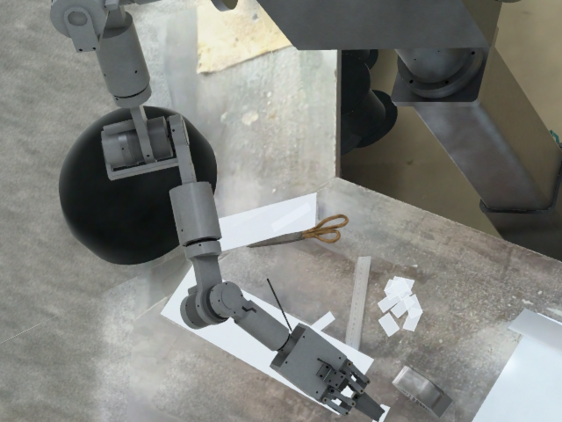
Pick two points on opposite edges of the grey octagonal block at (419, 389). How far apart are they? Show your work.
True span: about 10.0 cm
Edges: (398, 373), (446, 409)
Apparent span = sqrt((446 - 398)^2 + (409 - 373)^2) = 60 px
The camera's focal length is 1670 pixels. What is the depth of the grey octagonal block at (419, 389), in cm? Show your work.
Distance from the camera = focal length * true span / apparent span = 1670 * 10.0 / 60 = 278.3 cm
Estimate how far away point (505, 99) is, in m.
2.669
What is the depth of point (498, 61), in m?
2.639
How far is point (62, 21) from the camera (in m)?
2.474
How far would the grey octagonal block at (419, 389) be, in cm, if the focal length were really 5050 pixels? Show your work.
Distance from the camera = focal length * true span / apparent span = 5050 * 10.0 / 60 = 841.7 cm
